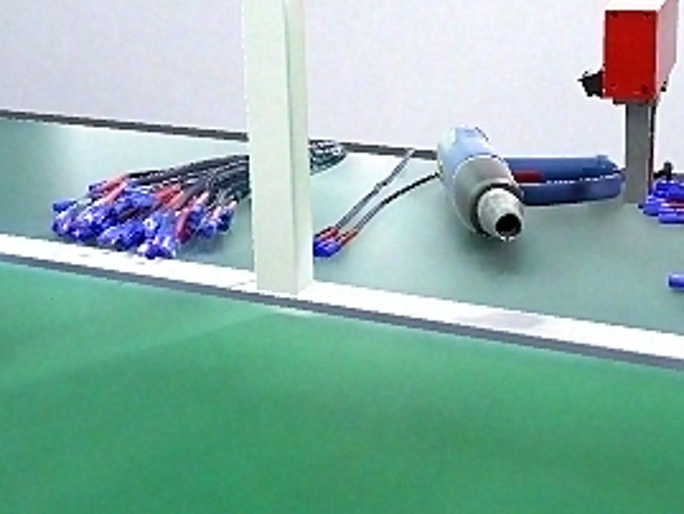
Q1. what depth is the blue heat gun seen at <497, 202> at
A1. 1.018 metres

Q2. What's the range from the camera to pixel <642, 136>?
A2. 1.050 metres

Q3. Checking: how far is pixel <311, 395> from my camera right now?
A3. 0.855 metres

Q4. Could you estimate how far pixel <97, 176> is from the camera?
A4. 1.373 metres

